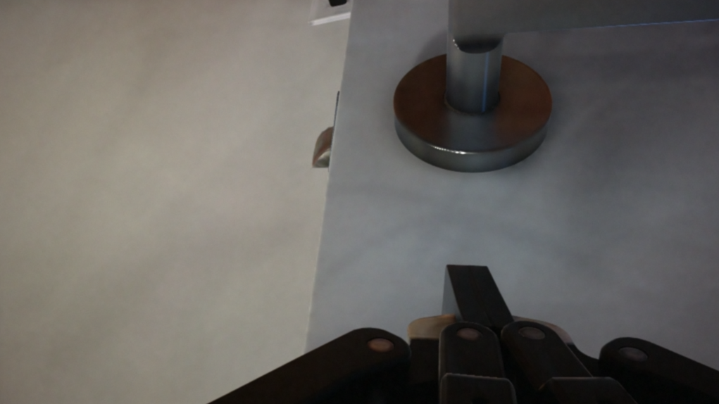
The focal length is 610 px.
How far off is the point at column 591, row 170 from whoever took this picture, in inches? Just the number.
9.5

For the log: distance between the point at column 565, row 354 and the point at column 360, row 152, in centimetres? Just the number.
15.6

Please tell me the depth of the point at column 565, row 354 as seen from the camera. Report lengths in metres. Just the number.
0.116

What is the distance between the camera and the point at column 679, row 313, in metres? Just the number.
0.197

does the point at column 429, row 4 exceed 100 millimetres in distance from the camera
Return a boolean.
True

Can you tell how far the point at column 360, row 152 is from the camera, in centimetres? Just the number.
25.9

